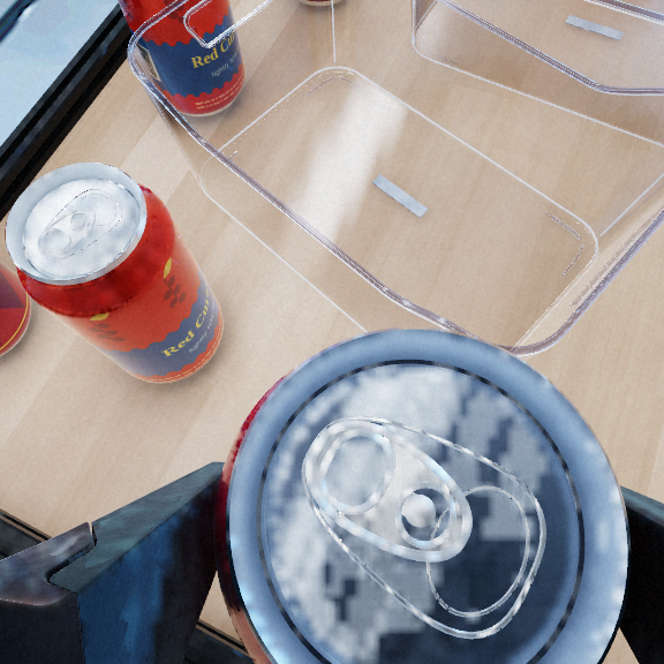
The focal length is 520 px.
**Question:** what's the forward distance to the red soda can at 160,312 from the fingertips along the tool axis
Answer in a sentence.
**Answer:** Along where the gripper points, the separation between its tips and the red soda can at 160,312 is 12.0 centimeters.

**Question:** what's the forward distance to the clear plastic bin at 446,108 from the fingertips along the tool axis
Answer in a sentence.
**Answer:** Along where the gripper points, the separation between its tips and the clear plastic bin at 446,108 is 27.2 centimeters.

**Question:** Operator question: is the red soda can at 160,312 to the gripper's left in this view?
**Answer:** Yep

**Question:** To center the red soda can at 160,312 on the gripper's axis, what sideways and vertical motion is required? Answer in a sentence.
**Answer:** The sideways and vertical offset from the gripper's axis to the red soda can at 160,312 is 9.2 centimeters left and 1.4 centimeters up.

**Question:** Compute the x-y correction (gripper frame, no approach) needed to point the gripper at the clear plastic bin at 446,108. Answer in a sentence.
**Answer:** To line the gripper up with the clear plastic bin at 446,108 in its own frame, it should move 5.0 centimeters right and 12.2 centimeters up.

